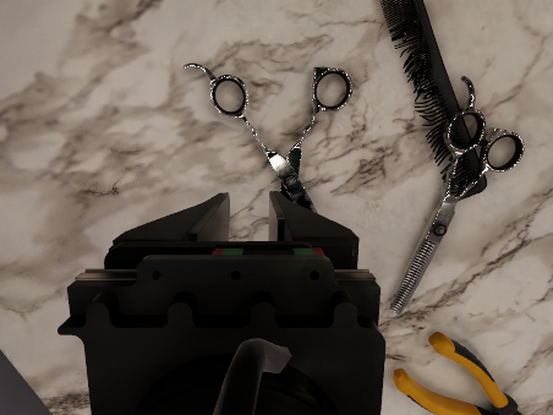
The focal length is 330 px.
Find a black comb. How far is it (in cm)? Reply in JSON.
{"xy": [436, 65], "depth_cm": 20.7}
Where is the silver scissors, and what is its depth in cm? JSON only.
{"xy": [427, 245], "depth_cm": 23.4}
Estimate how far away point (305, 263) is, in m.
0.084
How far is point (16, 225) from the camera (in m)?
0.243
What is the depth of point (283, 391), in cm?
7.2
